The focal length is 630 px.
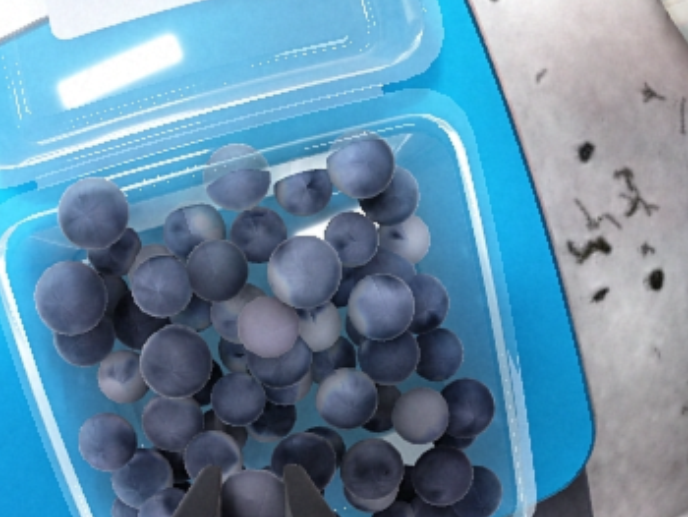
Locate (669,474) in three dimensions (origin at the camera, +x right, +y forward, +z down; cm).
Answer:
(14.0, 23.5, 8.9)

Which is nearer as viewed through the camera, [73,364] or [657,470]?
[73,364]

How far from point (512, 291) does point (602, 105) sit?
0.091 metres

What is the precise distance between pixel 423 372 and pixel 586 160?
0.366ft

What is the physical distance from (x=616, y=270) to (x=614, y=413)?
0.056 m

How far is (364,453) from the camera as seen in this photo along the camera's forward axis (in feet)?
0.449

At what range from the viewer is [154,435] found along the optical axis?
134 mm

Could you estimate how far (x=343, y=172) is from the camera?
130mm

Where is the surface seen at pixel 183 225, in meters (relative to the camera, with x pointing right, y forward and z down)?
(-0.035, 0.137, -0.008)

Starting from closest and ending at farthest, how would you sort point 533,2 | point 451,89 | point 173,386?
point 173,386, point 451,89, point 533,2

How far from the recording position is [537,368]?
0.564 feet

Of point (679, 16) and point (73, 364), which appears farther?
point (679, 16)

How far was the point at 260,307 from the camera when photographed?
0.130 metres

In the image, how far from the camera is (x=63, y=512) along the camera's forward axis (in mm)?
157

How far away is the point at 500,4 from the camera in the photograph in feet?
0.664

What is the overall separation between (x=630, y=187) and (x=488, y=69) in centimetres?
9.1

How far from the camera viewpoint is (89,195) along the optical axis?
0.116m
